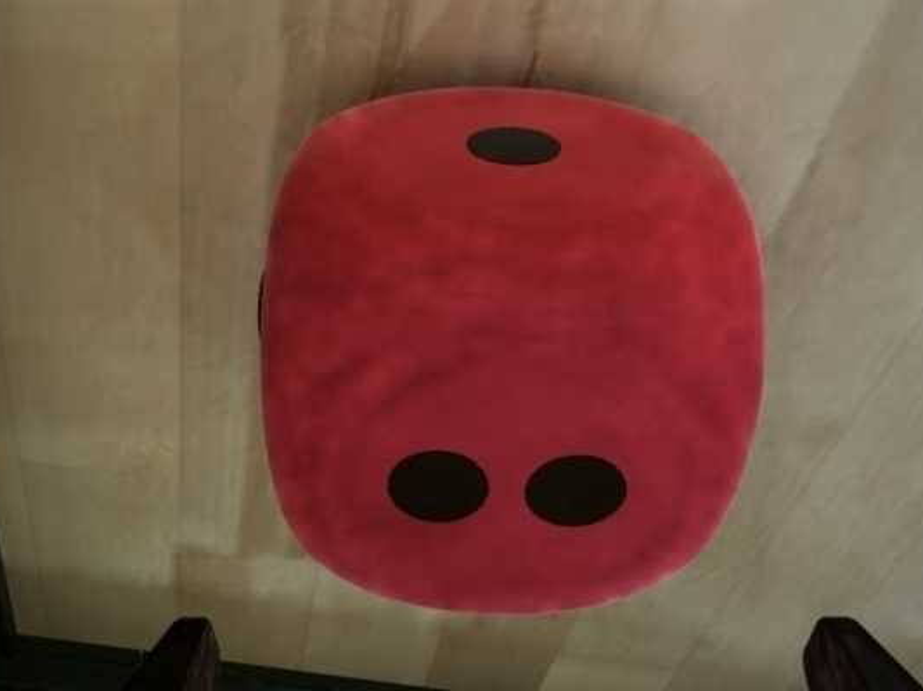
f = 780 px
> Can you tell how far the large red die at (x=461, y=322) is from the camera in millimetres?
roughly 106 mm
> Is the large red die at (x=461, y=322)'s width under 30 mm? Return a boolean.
false
